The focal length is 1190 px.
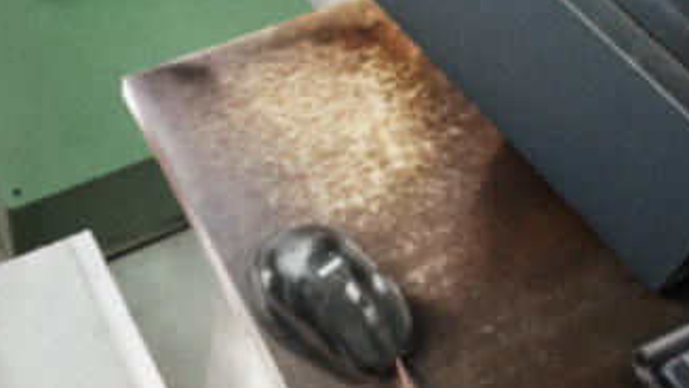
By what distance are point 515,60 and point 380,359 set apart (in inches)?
9.81

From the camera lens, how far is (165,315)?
1671 millimetres

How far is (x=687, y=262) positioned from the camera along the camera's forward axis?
2.918ft

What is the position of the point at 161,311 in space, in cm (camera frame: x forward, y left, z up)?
(167.3, 25.8, -16.5)

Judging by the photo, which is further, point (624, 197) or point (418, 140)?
point (418, 140)

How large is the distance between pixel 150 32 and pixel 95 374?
0.620 meters

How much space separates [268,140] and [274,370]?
190mm

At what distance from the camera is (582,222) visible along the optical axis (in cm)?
95.8

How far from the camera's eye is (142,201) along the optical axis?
1.604m

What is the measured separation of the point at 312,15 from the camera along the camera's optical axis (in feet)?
3.348

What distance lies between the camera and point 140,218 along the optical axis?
164.2 cm

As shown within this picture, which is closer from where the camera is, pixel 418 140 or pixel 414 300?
pixel 414 300

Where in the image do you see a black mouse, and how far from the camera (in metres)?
(357, 323), 0.850 metres

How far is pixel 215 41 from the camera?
1.626 meters

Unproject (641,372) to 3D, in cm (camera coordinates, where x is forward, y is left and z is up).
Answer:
(88.8, -20.6, -12.4)

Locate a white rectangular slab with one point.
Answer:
(7, 355)

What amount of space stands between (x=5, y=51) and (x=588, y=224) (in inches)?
35.85

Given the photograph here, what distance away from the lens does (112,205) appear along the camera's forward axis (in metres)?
1.570
